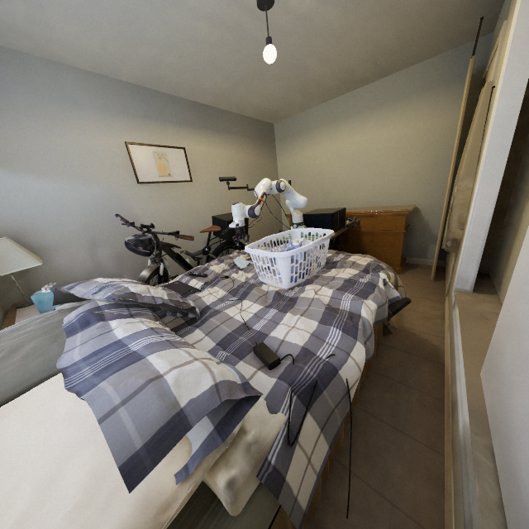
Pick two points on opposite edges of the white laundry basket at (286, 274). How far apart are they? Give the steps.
Actual size ≈ 53.7 cm
Edge pixels: (256, 271), (329, 239)
Apparent size = √((329 - 256)² + (271 - 239)²) = 80 px
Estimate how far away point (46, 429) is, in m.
0.457
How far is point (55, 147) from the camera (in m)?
1.653
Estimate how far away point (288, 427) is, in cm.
49.6
